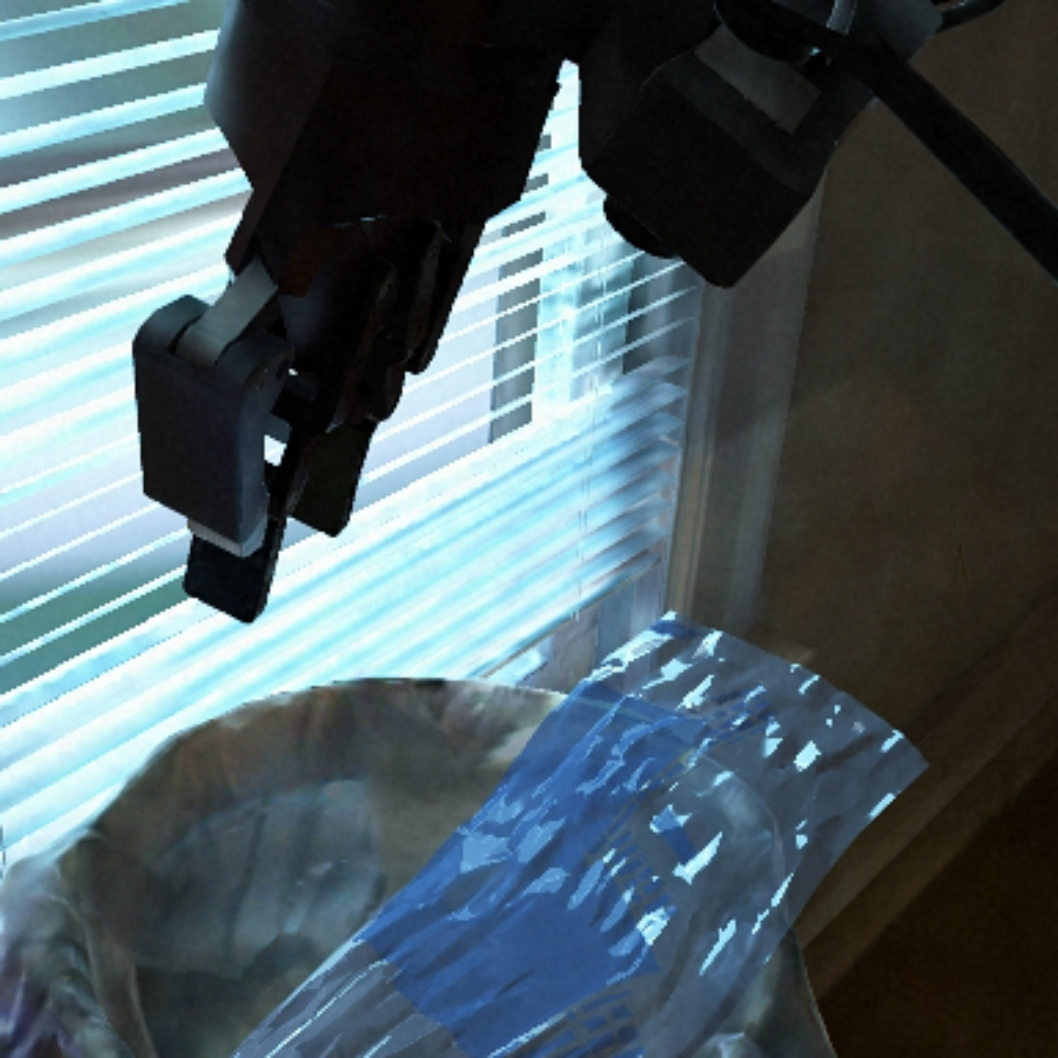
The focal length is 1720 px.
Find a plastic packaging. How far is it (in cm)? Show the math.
Position in the image: (596, 935)
Opposite edges: (478, 813), (713, 1033)
Size in pixels = √((713 − 478)² + (1033 − 813)²) = 322 px
Physical size ≈ 9.7 cm
Distance from the camera = focal length × physical size ÷ size in pixels = 1720 × 9.7 ÷ 322 = 51.8 cm
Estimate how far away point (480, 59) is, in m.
0.339
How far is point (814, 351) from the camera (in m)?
1.141
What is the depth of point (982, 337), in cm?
136.2
